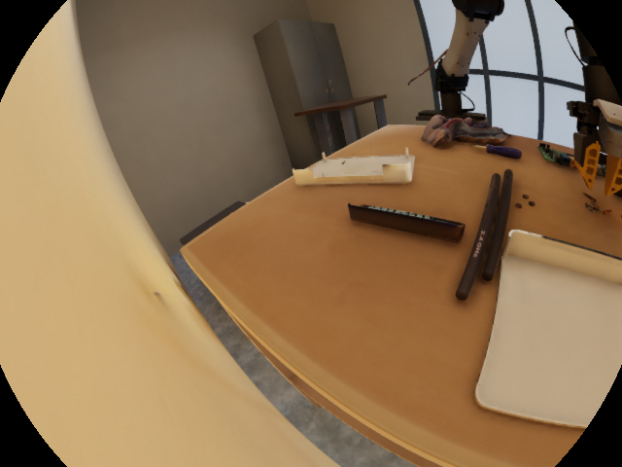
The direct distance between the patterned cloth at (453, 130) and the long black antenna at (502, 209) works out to 10.7 inches.
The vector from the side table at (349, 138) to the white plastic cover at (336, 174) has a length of 65.8 inches.
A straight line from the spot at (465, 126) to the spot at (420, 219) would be 12.7 inches long.
